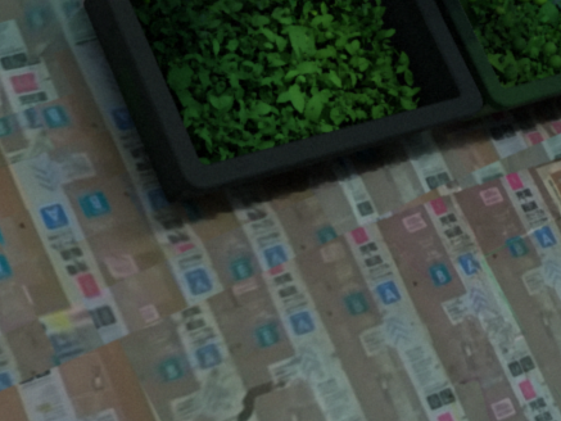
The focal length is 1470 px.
### Does the gap between the lens and the spot at (x=140, y=63) exceed 0.7 meters?
Yes

### What's the range from the camera to the spot at (x=77, y=298)? I need it in m. Leave out the unit.
1.21

### Depth reading at the spot at (x=41, y=226)? I need it in m. Leave out the unit.
1.23

### Is distance camera to the spot at (x=447, y=270) smaller than 3 meters?
Yes

### Tell me the distance from the viewpoint to the spot at (x=261, y=99). I need it in m. Leave out the unit.
1.36

### How far apart are the spot at (x=542, y=313) and the spot at (x=140, y=63) in real space, point to point? I need it in m. Leave out the unit.
0.46

### Compute the norm of the vector from the spot at (x=243, y=356) to the spot at (x=77, y=298). I need it in m. Leave out the unit.
0.15

